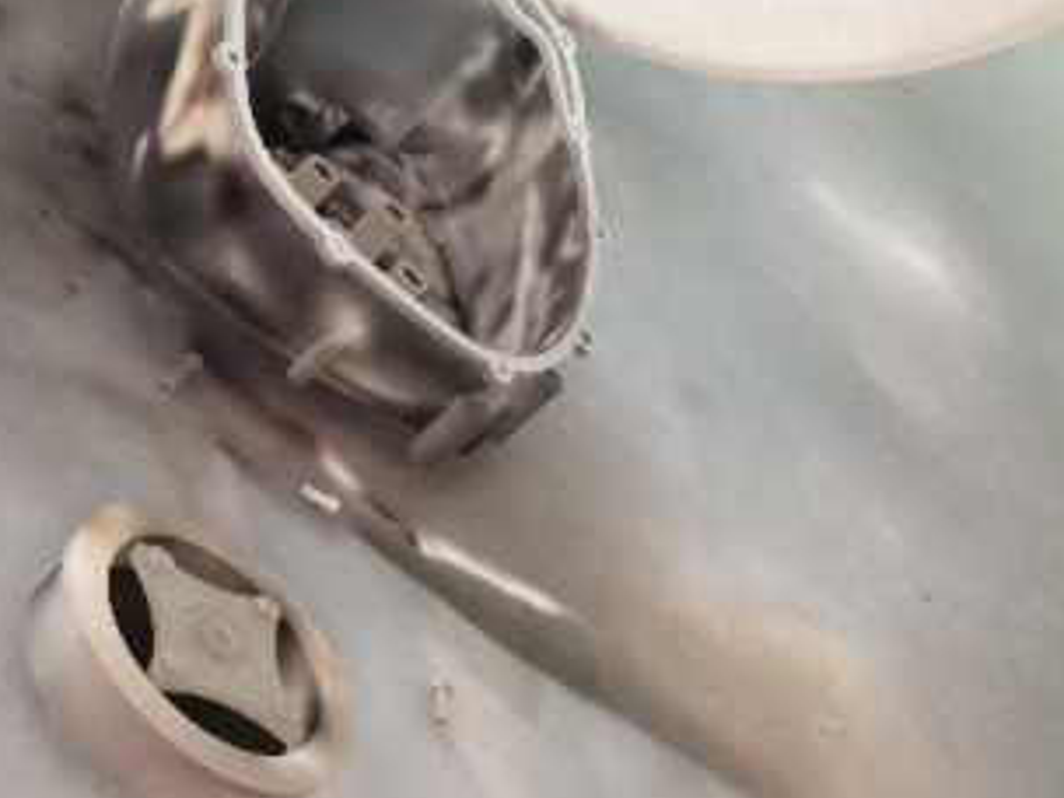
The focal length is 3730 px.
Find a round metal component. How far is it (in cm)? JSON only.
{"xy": [152, 596], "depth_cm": 128.4}
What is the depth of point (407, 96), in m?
1.726
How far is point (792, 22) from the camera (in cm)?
183.2
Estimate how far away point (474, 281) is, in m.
1.659
